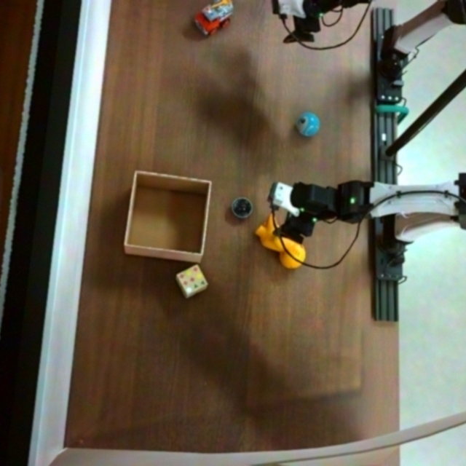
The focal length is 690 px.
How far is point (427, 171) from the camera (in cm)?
270.3
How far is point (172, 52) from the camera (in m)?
1.858
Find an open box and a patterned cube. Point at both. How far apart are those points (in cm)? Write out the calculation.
Open box: at (180, 230), depth ≈ 174.1 cm
Patterned cube: at (193, 284), depth ≈ 166.0 cm
Gap in the image plane ≈ 13.6 cm
Depth gap = 174.1 − 166.0 = 8.1 cm
Total distance = √(gap in the image plane² + depth gap²) = √(13.6² + 8.1²) = 15.8 cm
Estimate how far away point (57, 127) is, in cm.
135.9
